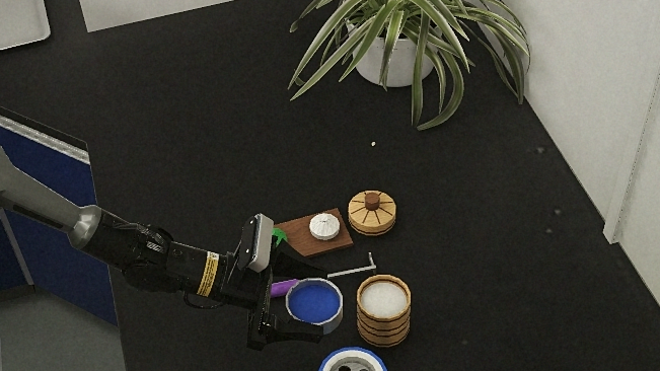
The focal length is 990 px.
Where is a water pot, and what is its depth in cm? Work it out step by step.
Position in the image: (318, 303)
Edge pixels: (287, 293), (342, 313)
Span in pixels = √((342 − 287)² + (313 − 293)²) = 59 px
Physical span ≈ 7.5 cm
Distance = focal length × physical span / span in pixels = 990 × 7.5 / 59 = 125.8 cm
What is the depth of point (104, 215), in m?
1.172
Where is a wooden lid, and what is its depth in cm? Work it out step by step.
Position in the image: (370, 210)
Edge pixels: (349, 212), (395, 212)
Span in pixels = 395 − 349 = 46 px
Physical span ≈ 7.0 cm
Distance = focal length × physical span / span in pixels = 990 × 7.0 / 46 = 150.7 cm
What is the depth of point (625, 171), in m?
1.365
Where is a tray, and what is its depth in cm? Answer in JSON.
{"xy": [4, 16], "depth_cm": 196.7}
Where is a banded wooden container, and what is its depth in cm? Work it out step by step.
Position in the image: (382, 303)
Edge pixels: (383, 274), (383, 332)
Span in pixels = 332 − 274 = 58 px
Physical span ≈ 8.0 cm
Distance = focal length × physical span / span in pixels = 990 × 8.0 / 58 = 136.6 cm
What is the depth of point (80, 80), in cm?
181.6
